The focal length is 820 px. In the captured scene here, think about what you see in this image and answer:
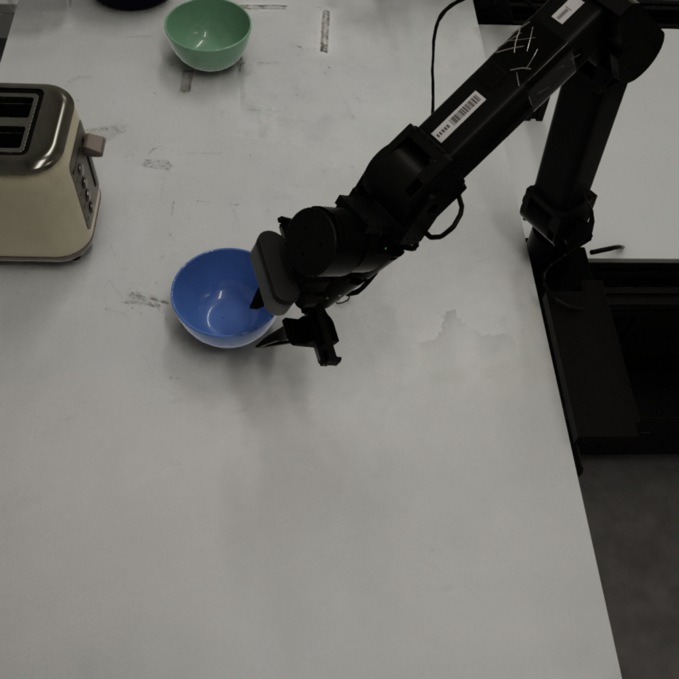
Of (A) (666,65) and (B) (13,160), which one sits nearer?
(B) (13,160)

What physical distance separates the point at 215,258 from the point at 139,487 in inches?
11.35

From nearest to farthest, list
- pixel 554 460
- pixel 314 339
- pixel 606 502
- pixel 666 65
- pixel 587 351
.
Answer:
pixel 314 339
pixel 554 460
pixel 587 351
pixel 666 65
pixel 606 502

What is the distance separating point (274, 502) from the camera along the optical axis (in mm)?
873

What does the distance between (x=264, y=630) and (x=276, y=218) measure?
0.538 meters

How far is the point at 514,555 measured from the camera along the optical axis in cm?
85.4

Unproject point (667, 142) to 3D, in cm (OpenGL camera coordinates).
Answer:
(52.1, 31.3, -129.5)

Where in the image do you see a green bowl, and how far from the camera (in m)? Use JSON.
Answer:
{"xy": [221, 29], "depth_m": 1.283}

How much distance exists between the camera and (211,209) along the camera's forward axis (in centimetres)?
110.0

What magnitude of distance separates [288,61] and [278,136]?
172 mm

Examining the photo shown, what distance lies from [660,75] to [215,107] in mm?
757

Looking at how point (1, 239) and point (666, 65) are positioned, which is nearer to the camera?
point (1, 239)

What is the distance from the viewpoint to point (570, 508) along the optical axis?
88.6 centimetres

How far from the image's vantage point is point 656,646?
1.545m

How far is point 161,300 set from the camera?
1.013m

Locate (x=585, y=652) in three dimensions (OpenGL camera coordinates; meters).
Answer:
(0.242, -0.308, -0.803)

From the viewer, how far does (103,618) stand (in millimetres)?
798

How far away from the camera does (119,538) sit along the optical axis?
2.765 ft
